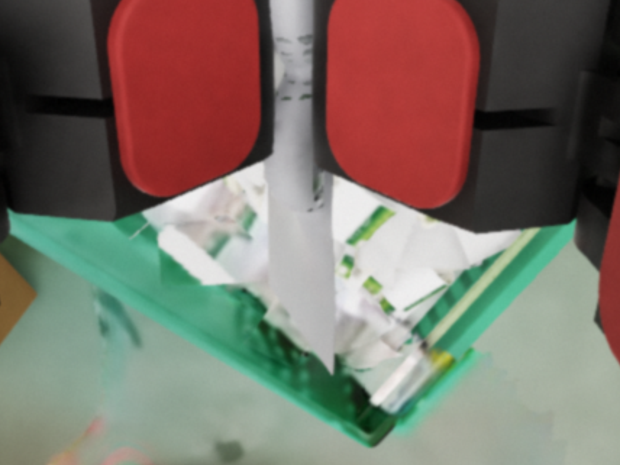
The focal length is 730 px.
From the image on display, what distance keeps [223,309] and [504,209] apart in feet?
1.941

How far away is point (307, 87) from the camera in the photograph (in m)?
0.144

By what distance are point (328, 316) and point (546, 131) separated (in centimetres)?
8.4

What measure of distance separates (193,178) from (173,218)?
50.9cm

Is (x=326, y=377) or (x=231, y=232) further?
(x=326, y=377)

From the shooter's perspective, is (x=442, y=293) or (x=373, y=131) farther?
(x=442, y=293)

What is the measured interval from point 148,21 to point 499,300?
56.5 cm

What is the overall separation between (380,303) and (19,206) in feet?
1.882

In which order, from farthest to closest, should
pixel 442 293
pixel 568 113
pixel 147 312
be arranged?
1. pixel 442 293
2. pixel 147 312
3. pixel 568 113

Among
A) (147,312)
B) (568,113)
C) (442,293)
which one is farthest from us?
(442,293)

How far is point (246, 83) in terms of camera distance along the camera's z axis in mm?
127

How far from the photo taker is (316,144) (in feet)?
0.449

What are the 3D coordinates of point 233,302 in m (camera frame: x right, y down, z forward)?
(-0.073, 0.067, 0.709)

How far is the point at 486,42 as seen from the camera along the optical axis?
0.331 feet

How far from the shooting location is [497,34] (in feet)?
0.326

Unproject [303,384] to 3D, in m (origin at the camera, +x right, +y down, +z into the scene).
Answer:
(-0.006, 0.141, 0.679)

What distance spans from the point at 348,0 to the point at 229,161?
0.115 ft

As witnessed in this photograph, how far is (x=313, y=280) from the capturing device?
7.10 inches

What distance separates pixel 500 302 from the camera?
632 mm

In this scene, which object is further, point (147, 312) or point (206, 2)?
point (147, 312)

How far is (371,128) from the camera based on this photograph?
4.72 inches

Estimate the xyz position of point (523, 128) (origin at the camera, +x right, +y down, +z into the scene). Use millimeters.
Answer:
(32, -16, 107)

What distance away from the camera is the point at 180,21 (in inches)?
4.37
